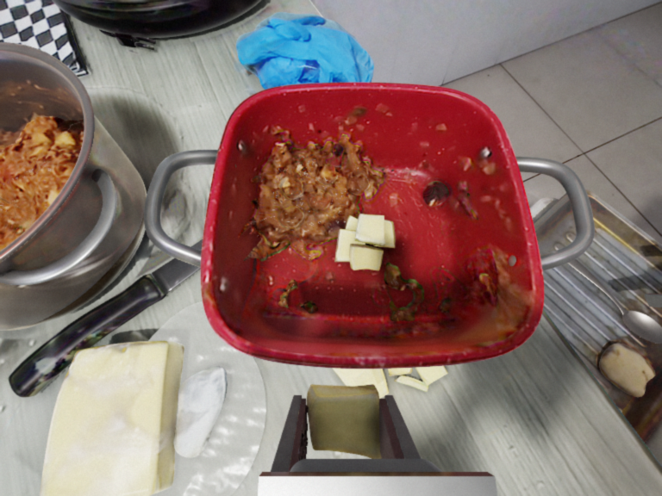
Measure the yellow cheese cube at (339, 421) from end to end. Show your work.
Physical span: about 2.9 cm
Edges: (308, 421), (379, 421)
Span in the image = 379 - 308 = 71 px
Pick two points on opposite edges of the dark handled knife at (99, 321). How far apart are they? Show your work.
Physical span: about 2.7 cm
Edges: (91, 310), (109, 333)
Span in the image = sqrt((109 - 91)^2 + (333 - 310)^2) = 29 px
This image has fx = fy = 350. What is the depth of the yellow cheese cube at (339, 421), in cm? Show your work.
Distance = focal length * physical span / span in the image = 350 * 2.9 / 71 = 14.3 cm
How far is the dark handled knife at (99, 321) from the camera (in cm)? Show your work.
Distance = focal length * physical span / span in the image = 350 * 2.7 / 29 = 32.6 cm
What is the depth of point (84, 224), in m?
0.273
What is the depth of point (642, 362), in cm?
54.5
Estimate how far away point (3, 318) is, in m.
0.281
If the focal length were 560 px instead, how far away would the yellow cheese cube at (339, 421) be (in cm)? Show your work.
Distance = focal length * physical span / span in the image = 560 * 2.9 / 71 = 22.9 cm
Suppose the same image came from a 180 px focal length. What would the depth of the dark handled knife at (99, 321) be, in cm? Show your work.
Distance = focal length * physical span / span in the image = 180 * 2.7 / 29 = 16.8 cm
